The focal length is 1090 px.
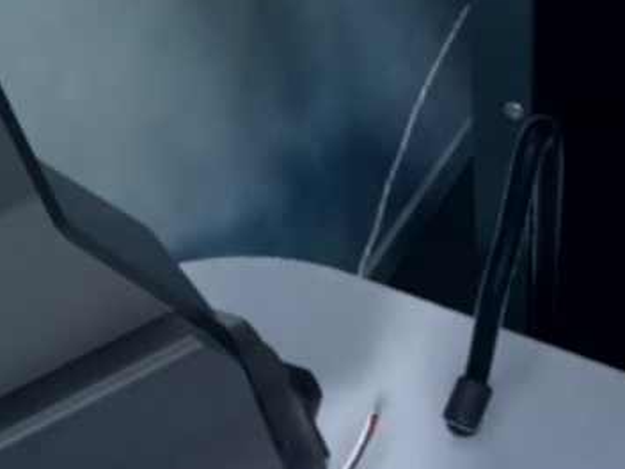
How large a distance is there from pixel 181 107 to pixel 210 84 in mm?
23

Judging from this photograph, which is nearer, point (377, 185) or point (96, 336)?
point (96, 336)

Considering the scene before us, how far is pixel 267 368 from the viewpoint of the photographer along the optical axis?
0.613 ft

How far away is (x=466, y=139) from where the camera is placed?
850mm

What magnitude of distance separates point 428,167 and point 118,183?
1.224 ft

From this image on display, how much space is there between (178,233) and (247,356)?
362mm

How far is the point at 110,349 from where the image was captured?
6.10 inches

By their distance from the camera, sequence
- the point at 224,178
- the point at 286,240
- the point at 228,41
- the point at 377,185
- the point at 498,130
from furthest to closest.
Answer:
the point at 377,185
the point at 286,240
the point at 224,178
the point at 228,41
the point at 498,130

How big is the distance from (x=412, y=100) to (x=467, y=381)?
1.470 ft

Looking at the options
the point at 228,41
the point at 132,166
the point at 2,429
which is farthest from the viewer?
the point at 228,41

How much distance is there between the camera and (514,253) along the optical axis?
1.016ft

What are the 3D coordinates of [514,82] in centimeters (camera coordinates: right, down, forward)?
(8.0, -6.1, 43.6)

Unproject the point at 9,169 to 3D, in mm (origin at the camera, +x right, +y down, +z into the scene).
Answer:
(-41, -9, 147)

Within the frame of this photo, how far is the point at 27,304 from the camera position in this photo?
15.3cm

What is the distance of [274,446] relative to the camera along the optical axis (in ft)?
0.565

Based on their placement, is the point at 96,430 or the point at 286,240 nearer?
the point at 96,430

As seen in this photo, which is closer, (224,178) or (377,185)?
(224,178)

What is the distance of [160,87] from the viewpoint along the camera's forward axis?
49.5cm

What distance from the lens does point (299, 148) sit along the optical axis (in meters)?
0.629

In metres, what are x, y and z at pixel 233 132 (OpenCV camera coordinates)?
(-0.041, -0.053, 0.561)

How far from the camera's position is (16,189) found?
14.9cm

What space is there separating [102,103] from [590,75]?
0.201m

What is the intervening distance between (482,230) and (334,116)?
6.75 inches
